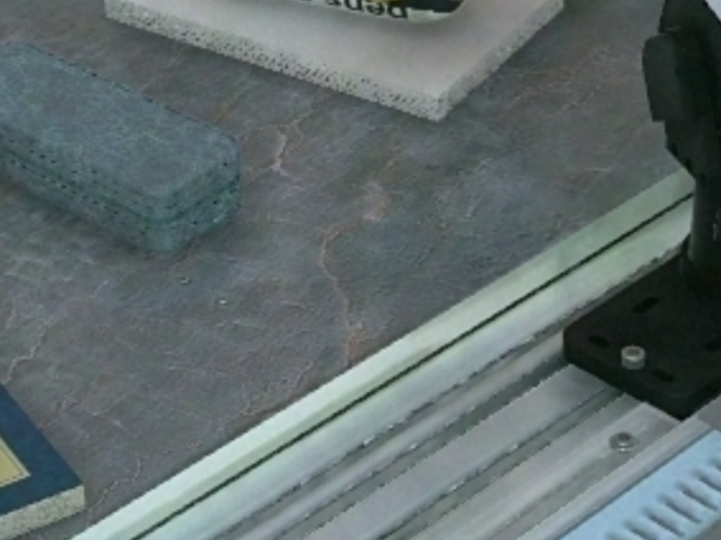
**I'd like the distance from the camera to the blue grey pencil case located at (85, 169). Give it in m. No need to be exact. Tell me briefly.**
Close to 1.13 m.

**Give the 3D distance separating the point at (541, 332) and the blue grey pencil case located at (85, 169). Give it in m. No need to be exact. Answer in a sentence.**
It comes to 0.22 m.

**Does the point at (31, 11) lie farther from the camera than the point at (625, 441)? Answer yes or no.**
Yes

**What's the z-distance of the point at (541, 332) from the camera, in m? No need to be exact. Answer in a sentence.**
The point at (541, 332) sits about 1.12 m away.

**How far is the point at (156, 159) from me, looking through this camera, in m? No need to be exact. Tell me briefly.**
1.13 m from the camera.

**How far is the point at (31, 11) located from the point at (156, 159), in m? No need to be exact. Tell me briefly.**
About 0.22 m apart.

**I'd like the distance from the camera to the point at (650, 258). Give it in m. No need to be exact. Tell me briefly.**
Estimated at 1.17 m.

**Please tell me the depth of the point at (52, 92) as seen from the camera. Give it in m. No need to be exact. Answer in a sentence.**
It's 1.18 m away.

